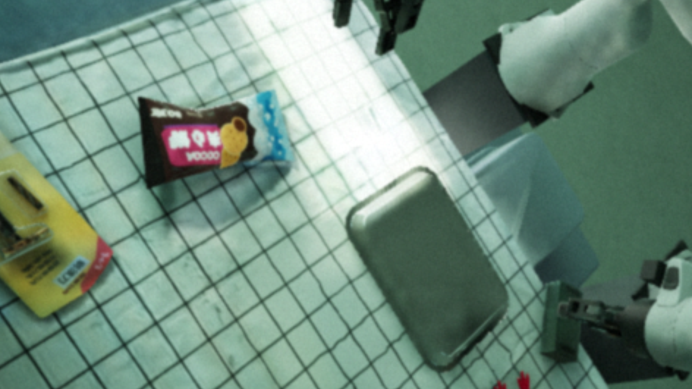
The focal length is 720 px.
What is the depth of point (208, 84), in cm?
89.6
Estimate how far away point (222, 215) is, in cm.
85.3
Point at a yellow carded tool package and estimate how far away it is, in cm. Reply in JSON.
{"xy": [18, 244], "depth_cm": 69.7}
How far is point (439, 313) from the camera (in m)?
0.963
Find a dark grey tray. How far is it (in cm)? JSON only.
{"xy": [433, 234], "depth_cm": 100.1}
